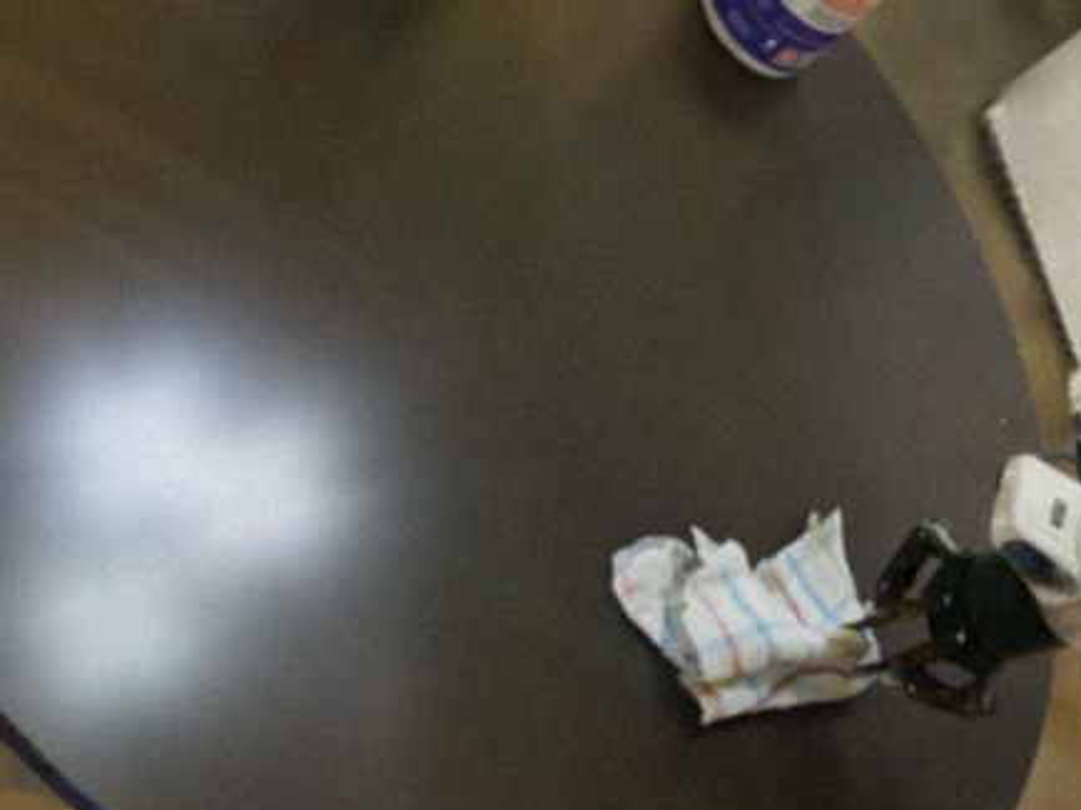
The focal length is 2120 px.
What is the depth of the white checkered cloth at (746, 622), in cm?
143.8
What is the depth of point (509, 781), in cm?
126.8
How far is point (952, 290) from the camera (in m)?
1.764
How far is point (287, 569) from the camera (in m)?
1.226
